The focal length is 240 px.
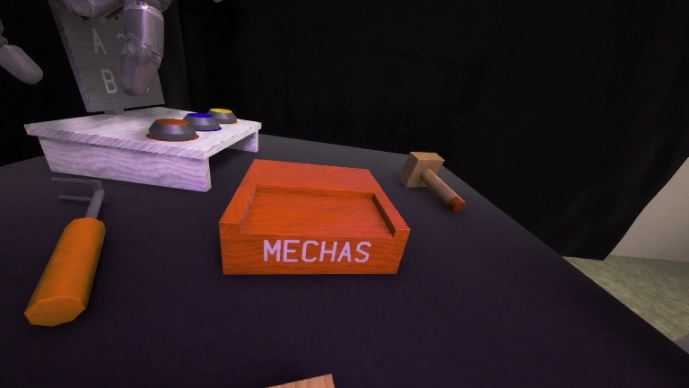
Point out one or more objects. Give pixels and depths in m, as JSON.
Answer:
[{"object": "red tejo", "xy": [176, 130], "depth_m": 0.256}, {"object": "bench", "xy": [78, 144], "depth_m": 0.244}, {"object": "blue tejo", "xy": [212, 123], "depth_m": 0.315}, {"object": "case", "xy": [281, 212], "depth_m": 0.186}, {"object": "tamper", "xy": [419, 169], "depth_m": 0.360}]

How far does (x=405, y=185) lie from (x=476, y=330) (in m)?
0.24

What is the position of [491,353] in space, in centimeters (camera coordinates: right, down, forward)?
(9.0, 9.8, 14.5)

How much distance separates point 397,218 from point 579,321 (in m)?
0.16

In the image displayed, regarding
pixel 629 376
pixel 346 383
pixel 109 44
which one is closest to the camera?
pixel 346 383

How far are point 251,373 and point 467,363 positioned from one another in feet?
0.39

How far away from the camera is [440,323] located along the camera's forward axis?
0.522ft

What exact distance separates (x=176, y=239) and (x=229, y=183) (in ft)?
0.38

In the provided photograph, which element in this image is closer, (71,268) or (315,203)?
(71,268)

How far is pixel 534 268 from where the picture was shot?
23.3 centimetres

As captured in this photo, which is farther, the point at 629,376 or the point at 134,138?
the point at 134,138

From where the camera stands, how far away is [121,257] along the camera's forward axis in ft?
0.55

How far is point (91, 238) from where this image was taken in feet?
0.52

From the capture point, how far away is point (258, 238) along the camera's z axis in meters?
0.16

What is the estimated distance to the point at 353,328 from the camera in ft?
0.48

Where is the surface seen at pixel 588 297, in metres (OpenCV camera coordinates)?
(0.213, 0.090, 0.206)

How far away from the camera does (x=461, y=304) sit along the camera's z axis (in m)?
0.18

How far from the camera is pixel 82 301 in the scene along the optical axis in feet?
0.41
